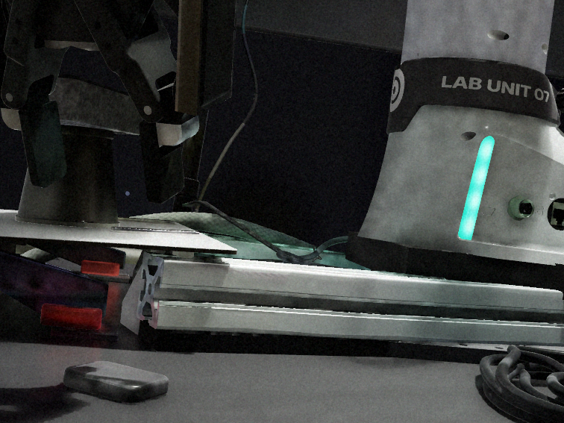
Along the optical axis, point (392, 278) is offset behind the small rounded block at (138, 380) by 17.0 cm.
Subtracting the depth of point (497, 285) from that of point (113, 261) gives 17.1 cm.
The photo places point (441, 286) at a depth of 55.3 cm.
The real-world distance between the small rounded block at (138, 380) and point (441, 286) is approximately 25.0 cm.
